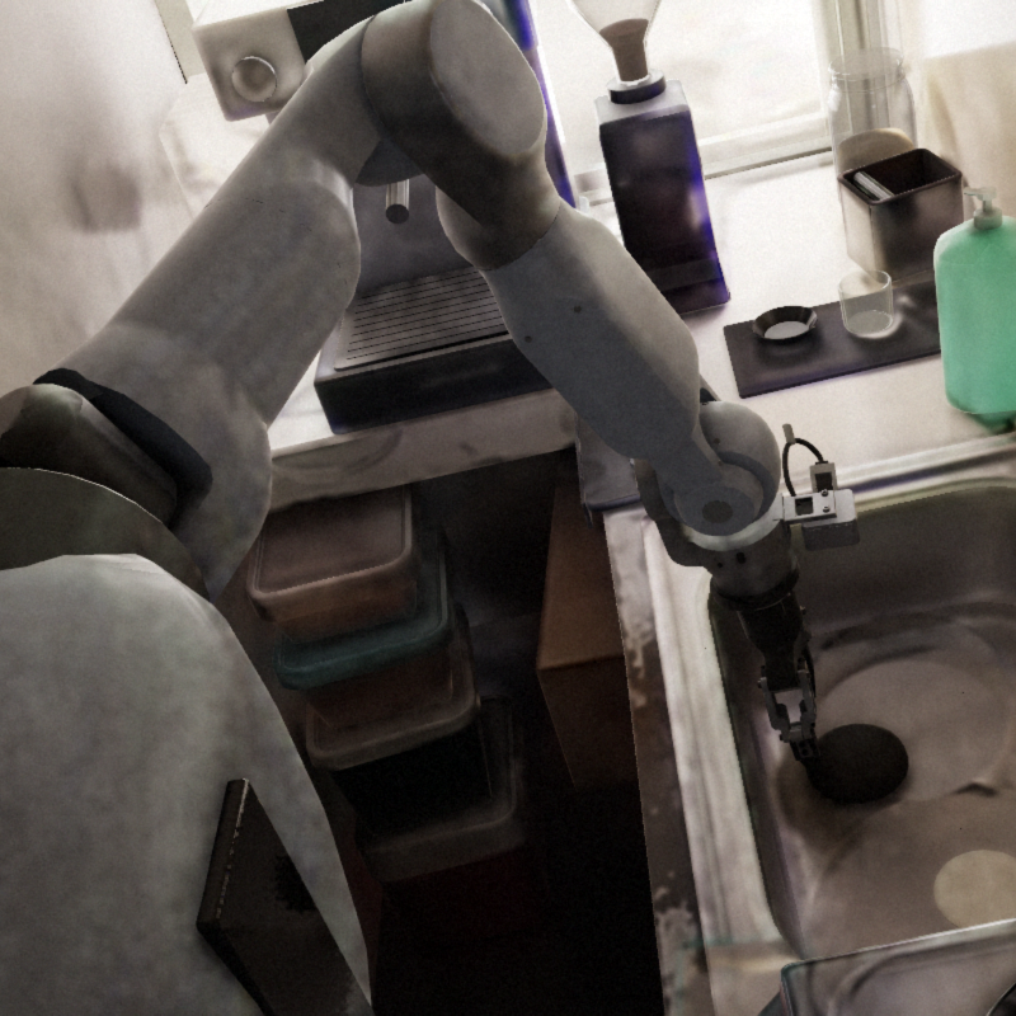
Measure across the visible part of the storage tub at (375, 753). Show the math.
Actual size ≈ 21.6 cm
Opposite edges: (307, 749), (479, 699)
Size in the image = sqrt((479 - 307)^2 + (749 - 699)^2) = 179 px
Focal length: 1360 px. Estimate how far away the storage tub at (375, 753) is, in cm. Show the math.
Distance = focal length * actual size / size in the image = 1360 * 21.6 / 179 = 164.1 cm
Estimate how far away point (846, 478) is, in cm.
129.0
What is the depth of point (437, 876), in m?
1.77
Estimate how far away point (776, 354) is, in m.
1.49
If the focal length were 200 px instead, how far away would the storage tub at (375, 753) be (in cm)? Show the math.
Distance = focal length * actual size / size in the image = 200 * 21.6 / 179 = 24.1 cm
